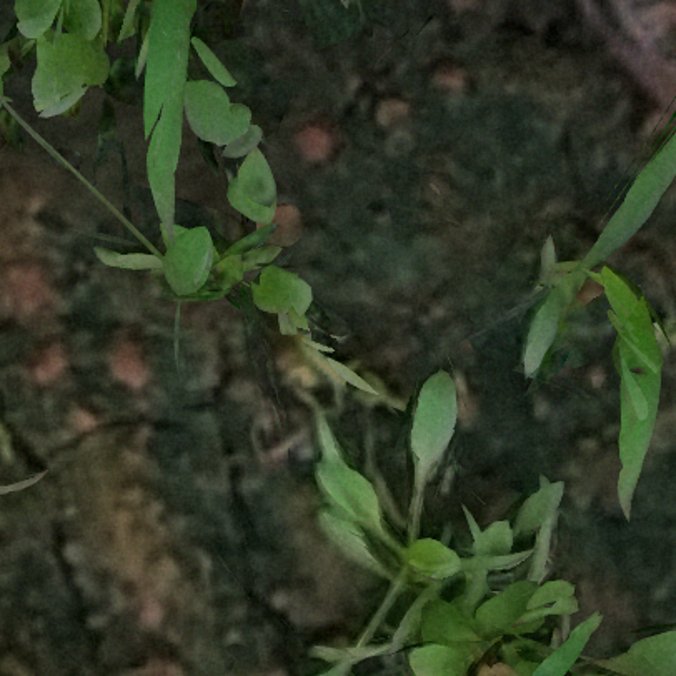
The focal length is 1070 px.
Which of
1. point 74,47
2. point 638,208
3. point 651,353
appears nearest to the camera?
point 651,353

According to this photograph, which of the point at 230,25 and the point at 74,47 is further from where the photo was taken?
the point at 230,25

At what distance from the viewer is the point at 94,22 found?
286 millimetres

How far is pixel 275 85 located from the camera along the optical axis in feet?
1.027

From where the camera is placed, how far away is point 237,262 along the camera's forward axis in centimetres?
29.7

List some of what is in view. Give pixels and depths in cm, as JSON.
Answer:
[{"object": "green weed", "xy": [232, 100], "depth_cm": 31.3}, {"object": "green grass tuft", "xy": [536, 335], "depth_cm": 29.1}]

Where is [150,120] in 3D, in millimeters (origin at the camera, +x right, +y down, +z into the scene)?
(-37, -43, 212)

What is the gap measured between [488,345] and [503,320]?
0.011 meters

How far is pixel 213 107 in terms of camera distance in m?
0.286

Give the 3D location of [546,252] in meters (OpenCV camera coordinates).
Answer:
(0.059, -0.024, 0.309)

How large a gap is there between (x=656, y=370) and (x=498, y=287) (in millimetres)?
102

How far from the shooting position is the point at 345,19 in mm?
316

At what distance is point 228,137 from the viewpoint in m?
0.282

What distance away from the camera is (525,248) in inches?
12.23

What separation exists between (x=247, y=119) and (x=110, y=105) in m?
0.044

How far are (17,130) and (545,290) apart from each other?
0.152m

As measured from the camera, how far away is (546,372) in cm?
30.8

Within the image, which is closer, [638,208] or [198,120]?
[638,208]
